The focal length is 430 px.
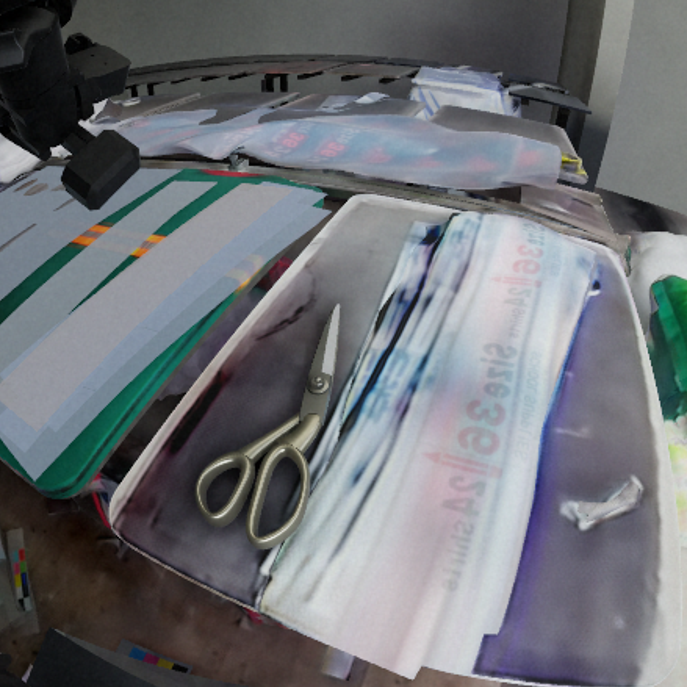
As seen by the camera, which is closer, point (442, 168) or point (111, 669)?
point (111, 669)

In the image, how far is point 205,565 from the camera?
0.233 m

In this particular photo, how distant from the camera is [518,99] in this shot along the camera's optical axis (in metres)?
1.682

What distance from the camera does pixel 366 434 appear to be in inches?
12.05

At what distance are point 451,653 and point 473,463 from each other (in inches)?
5.19

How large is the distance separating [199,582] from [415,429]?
0.183 metres

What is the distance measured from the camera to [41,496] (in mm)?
1034

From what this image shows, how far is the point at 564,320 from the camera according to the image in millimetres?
398

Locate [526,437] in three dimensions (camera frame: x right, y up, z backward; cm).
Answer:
(13.6, -7.2, -29.5)

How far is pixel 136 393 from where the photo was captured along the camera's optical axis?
338 millimetres

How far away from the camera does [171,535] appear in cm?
24.6

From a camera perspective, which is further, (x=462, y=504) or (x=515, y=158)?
(x=515, y=158)

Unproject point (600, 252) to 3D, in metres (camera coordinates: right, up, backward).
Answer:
(0.359, 0.126, -0.515)

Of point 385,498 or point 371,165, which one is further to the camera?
point 371,165

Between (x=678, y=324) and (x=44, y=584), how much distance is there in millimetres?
1783

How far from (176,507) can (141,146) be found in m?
0.878

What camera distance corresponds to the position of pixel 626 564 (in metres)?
0.218
